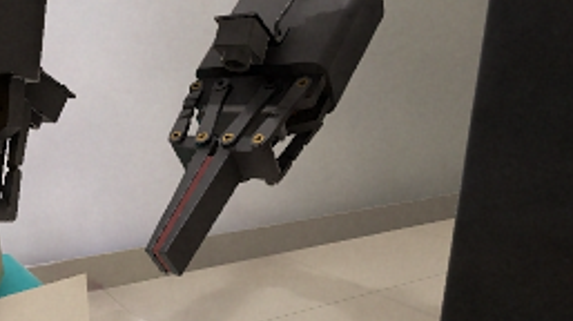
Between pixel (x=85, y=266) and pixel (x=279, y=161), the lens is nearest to pixel (x=279, y=161).
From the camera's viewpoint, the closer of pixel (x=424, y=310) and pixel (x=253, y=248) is pixel (x=424, y=310).
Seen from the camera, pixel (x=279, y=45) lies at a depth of 0.345 metres.
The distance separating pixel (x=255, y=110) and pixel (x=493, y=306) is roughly 0.308 metres.
